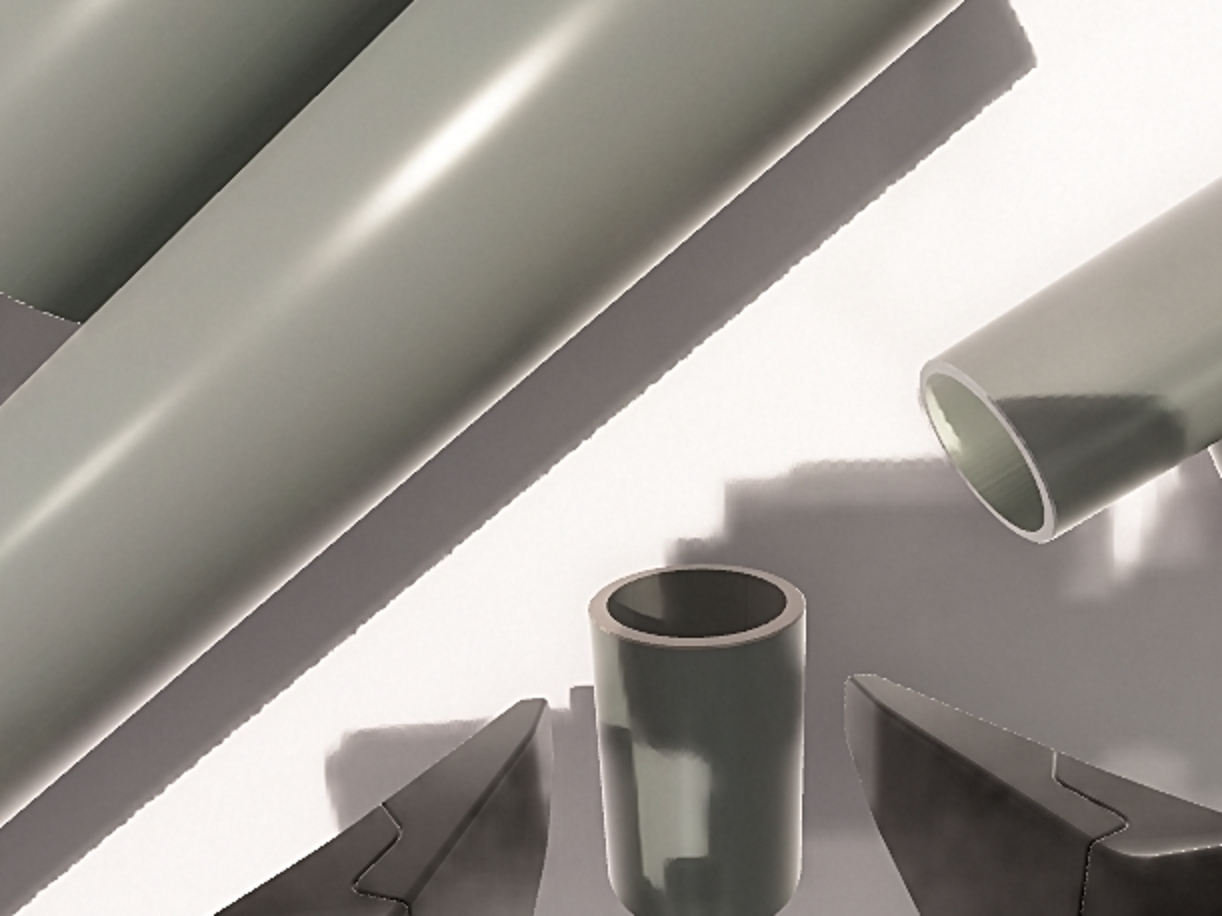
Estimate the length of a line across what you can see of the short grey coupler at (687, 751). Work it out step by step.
True span ≈ 2.9 cm
Endpoints: (598, 751), (803, 751)
Span in pixels = 803 - 598 = 205 px
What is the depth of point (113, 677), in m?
0.085
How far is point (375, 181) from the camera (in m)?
0.066
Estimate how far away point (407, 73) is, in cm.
6.6
